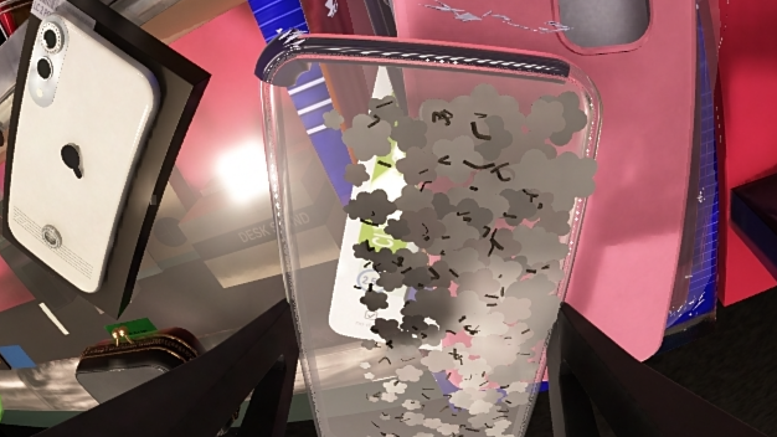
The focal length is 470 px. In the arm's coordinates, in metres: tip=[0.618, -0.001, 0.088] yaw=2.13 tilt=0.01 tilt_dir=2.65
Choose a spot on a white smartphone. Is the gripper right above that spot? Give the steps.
White smartphone: at (88, 82)
Where the gripper would land: (425, 247)
Offset right in the image ≈ -0.144 m
Offset up in the image ≈ 0.044 m
Image right, in the arm's axes = (cos(yaw), sin(yaw)) = (cos(2.13), sin(2.13)) = (-0.531, 0.848)
Image up, in the arm's axes = (-sin(yaw), cos(yaw)) = (-0.848, -0.531)
Move = offset right × image right + offset up × image up = -0.144 × (-0.531, 0.848) + 0.044 × (-0.848, -0.531) = (0.039, -0.145) m
Goal = tip + move = (0.618, -0.001) + (0.039, -0.145) = (0.657, -0.146) m
Length of the move = √(0.039² + (-0.145)²) = 0.150 m
Lined up (within 0.02 m)? 0.150 ≥ 0.02, so no
